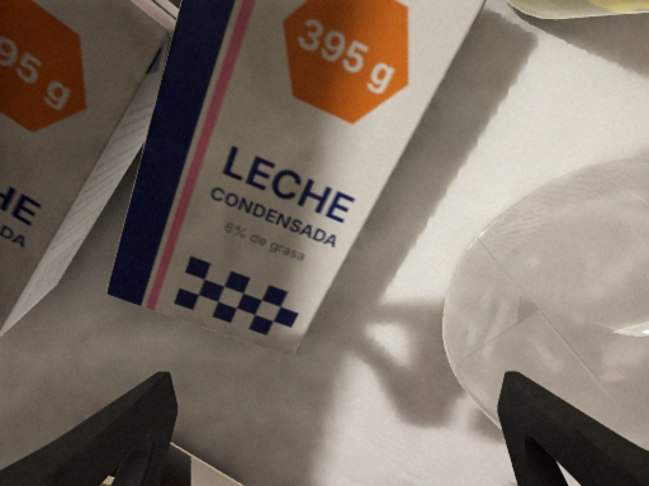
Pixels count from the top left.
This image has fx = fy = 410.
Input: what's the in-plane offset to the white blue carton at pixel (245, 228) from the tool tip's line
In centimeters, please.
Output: 2.5 cm to the left / 3.5 cm up
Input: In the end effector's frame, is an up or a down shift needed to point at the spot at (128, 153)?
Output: up
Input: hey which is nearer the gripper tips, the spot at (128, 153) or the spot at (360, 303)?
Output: the spot at (360, 303)
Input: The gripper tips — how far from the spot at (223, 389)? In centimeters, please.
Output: 10.6 cm
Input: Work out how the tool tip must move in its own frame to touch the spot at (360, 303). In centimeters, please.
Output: 1.1 cm to the right / 1.7 cm down / 6.5 cm forward
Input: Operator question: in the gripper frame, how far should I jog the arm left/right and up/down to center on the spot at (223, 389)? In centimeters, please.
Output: 5.2 cm to the left / 6.6 cm down
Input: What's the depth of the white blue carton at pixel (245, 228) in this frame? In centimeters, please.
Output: 11.3 cm
